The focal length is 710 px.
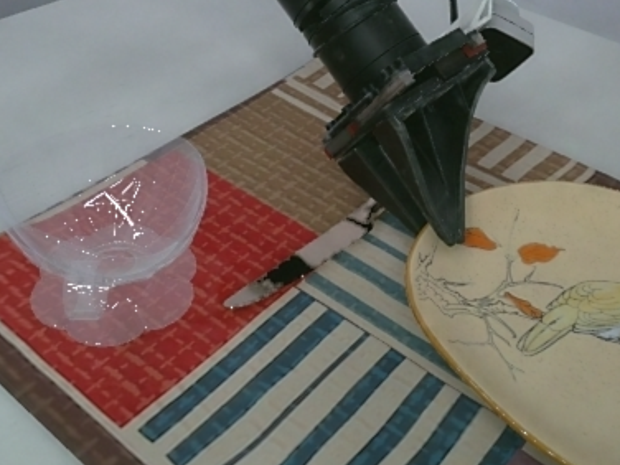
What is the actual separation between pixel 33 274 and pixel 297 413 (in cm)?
18.0

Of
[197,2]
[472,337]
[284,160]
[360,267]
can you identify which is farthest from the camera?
[197,2]

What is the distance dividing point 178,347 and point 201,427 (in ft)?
0.173

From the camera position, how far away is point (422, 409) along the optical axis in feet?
1.191

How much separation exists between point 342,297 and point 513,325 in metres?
0.097

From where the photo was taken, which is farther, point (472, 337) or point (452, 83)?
point (452, 83)

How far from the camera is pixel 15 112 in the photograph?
1.792 feet

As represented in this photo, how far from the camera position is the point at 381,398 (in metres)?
0.367

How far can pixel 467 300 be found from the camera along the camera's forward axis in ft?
1.249

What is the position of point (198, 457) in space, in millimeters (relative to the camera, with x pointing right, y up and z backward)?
(-53, -106, -334)

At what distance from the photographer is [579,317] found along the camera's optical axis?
0.383 metres

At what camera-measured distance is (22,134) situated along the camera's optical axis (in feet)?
1.723

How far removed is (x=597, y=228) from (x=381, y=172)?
136 millimetres

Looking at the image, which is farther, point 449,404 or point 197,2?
point 197,2

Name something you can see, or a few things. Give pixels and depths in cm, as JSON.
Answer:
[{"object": "clear glass cup", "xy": [106, 195], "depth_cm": 41.3}, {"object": "knife", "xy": [259, 287], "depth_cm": 41.2}, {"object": "beige round plate", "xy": [601, 365], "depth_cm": 36.0}]

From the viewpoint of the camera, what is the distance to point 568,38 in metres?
0.696

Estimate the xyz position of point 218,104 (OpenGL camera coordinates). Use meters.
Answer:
(-0.075, 0.104, -0.572)

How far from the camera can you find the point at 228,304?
1.310 feet
